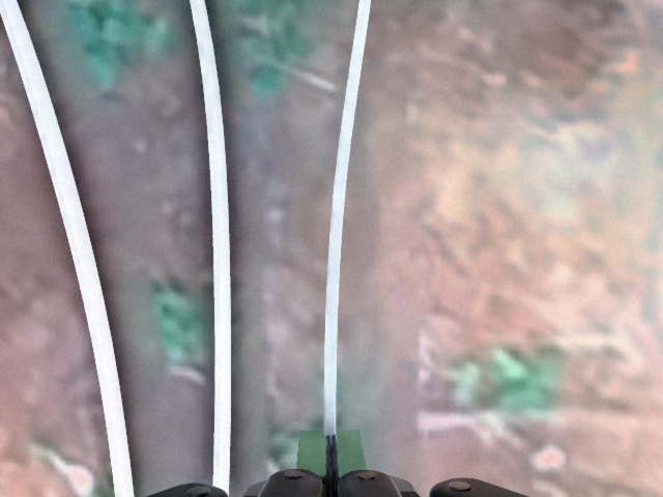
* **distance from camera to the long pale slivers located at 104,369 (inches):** 8.7
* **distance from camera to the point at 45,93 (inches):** 9.2
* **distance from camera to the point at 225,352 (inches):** 8.8
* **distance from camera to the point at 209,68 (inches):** 8.9
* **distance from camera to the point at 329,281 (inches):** 6.2
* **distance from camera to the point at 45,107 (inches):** 9.1
